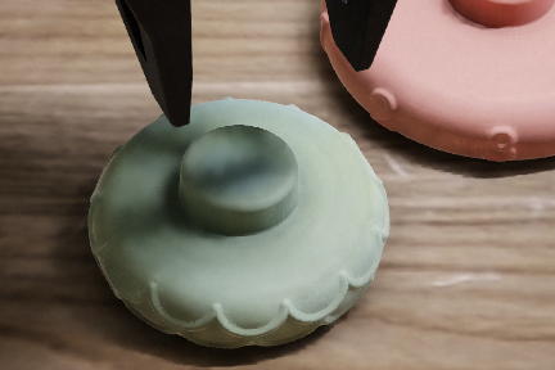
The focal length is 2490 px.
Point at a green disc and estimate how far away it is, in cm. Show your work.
Pixel: (246, 184)
Opposite edges: (88, 222), (389, 222)
Span in the image = 389 - 88 = 301 px
Actual span: about 6.6 cm
Depth = focal length * actual span / span in the image = 2490 * 6.6 / 301 = 54.6 cm
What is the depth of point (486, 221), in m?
0.571
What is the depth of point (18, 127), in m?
0.586
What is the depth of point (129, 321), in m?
0.548
